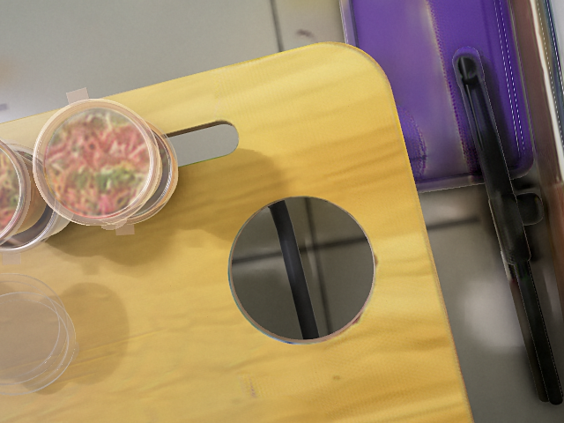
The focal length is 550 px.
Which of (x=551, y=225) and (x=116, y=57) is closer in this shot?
(x=551, y=225)

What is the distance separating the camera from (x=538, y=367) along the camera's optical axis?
1.612 ft

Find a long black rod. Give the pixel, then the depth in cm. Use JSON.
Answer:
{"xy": [508, 204], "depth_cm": 48.1}

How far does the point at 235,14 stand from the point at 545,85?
0.288 metres

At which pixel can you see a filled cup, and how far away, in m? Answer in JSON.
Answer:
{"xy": [90, 178], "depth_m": 0.241}

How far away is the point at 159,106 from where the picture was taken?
0.304m

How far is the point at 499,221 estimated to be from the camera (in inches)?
19.11

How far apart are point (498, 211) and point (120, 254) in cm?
33.2

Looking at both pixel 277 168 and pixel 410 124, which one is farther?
pixel 410 124

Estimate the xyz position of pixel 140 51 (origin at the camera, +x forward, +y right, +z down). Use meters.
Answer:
(0.536, -0.135, -0.153)

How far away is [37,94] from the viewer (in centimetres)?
54.0

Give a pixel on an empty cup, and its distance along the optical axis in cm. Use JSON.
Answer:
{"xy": [0, 338], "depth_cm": 27.5}

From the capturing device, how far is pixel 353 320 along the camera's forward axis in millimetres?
300

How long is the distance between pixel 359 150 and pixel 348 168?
11 millimetres

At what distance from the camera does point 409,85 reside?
1.683 feet

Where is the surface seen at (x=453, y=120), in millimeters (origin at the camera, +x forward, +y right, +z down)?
(509, 159, -85)

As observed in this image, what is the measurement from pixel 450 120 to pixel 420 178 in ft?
0.200

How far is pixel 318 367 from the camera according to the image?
297mm

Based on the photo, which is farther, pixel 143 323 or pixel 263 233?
pixel 263 233

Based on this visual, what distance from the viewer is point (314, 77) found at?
0.978 ft
